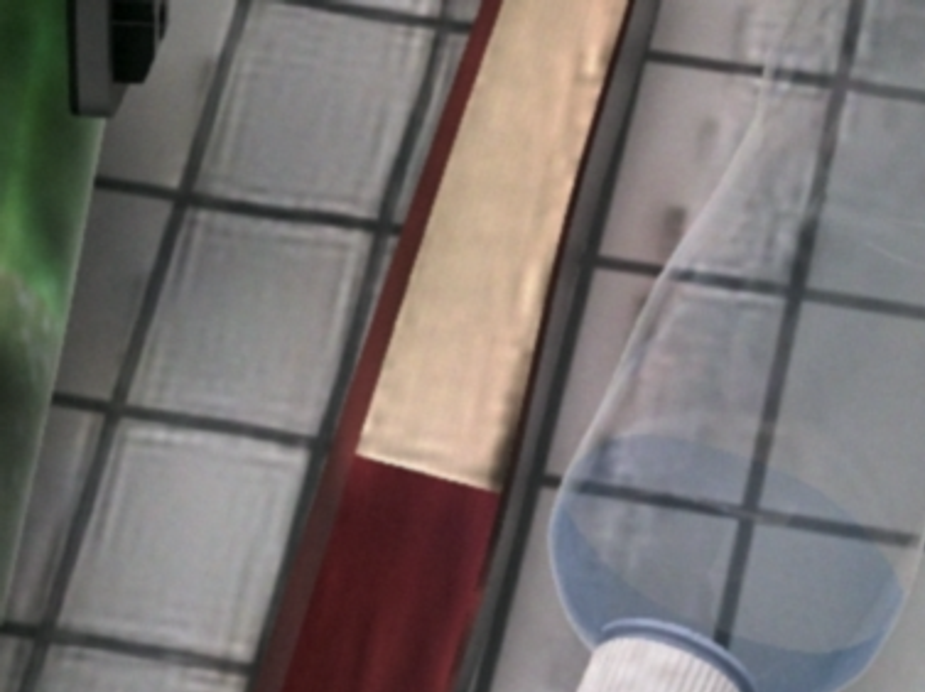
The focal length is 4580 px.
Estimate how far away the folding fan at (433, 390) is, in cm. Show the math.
True size: about 3.3 cm
Opposite edges: (356, 366), (539, 423)
Size in pixels = sqrt((539 - 356)^2 + (423 - 366)^2) = 192 px
Depth = focal length * true size / size in pixels = 4580 * 3.3 / 192 = 78.7 cm
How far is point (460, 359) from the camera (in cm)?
79.7
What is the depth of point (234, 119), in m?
0.848
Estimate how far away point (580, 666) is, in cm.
78.4
